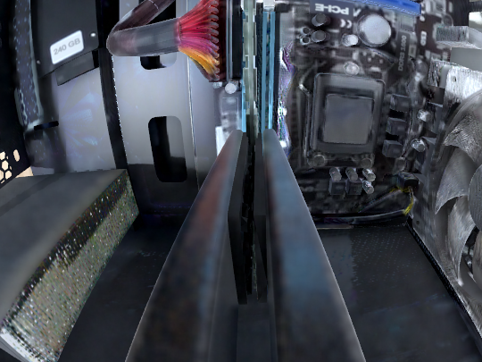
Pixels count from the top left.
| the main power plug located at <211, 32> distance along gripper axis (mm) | 43 |
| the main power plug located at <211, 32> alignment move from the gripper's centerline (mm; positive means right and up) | [-20, +51] |
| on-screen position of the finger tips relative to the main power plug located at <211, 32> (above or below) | below |
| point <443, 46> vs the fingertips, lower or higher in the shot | higher |
